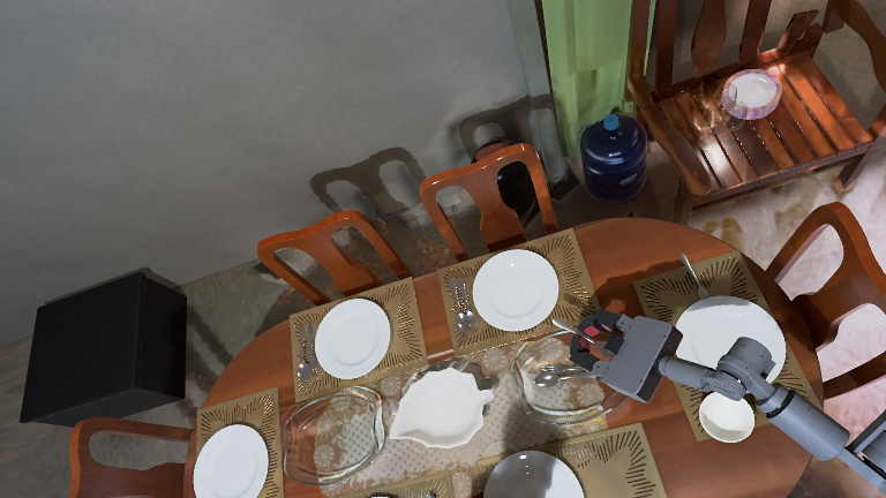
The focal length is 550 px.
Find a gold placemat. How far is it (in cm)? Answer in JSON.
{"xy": [675, 303], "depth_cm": 153.0}
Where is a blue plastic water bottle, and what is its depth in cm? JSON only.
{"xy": [623, 163], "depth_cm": 225.7}
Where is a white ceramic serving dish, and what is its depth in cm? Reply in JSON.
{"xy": [428, 407], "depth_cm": 160.3}
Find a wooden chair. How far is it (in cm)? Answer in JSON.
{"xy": [324, 248], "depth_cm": 170.2}
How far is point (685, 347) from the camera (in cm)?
146.1
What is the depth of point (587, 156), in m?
2.31
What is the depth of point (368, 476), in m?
1.58
